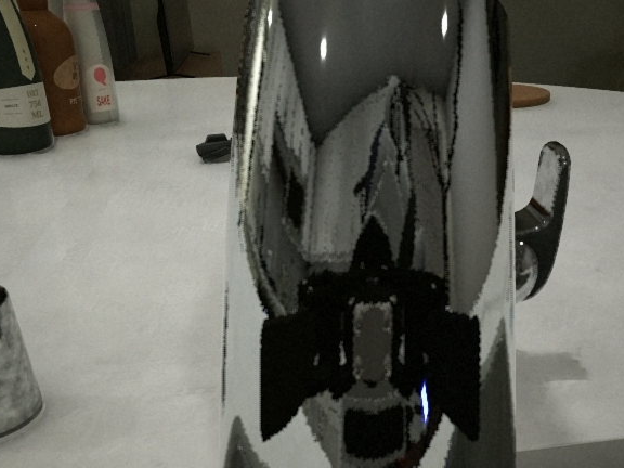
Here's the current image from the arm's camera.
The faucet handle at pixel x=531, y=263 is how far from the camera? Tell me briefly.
The faucet handle at pixel x=531, y=263 sits about 30.8 cm away.
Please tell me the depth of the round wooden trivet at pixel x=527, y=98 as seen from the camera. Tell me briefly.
Estimated at 101.4 cm.
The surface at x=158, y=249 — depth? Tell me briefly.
Maybe 53.3 cm.
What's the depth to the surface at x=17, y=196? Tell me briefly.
Depth: 68.5 cm.
